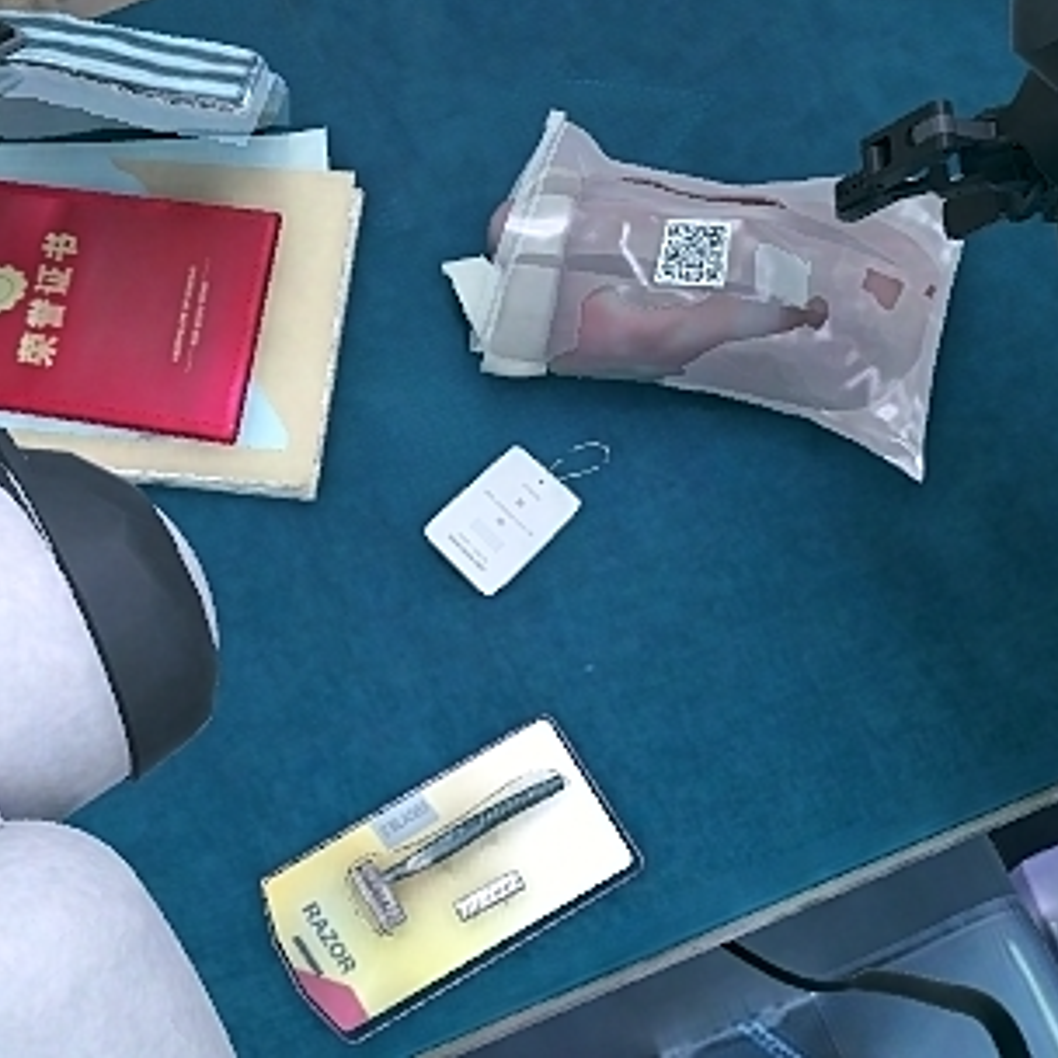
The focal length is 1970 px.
How long is the packaged razor, measured along its longest visible side? No need to be exact. About 19 centimeters.
Set the gripper width for the packaged razor: how wide is it? No need to be exact. About 9 centimeters.
Tell me the distance from the viewpoint to the red certificate book at (64, 325). No need to be exact. About 121 centimeters.
From the red certificate book at (64, 325), how far is the cream spiral notebook at (332, 200)? No need to be exact. About 19 centimeters.
Need the closer of the packaged razor and the cream spiral notebook at (332, 200) to the camera. The packaged razor.
